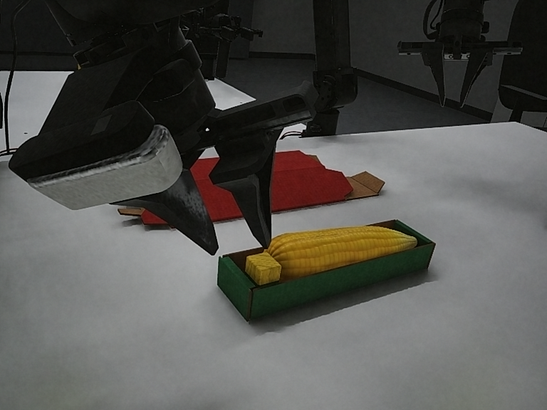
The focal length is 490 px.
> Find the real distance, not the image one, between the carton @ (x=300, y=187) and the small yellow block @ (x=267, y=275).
26.3 centimetres.
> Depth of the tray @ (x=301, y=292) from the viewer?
44.0 centimetres.
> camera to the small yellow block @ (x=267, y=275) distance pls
41.2 centimetres.
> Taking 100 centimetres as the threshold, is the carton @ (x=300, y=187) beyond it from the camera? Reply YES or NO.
NO.
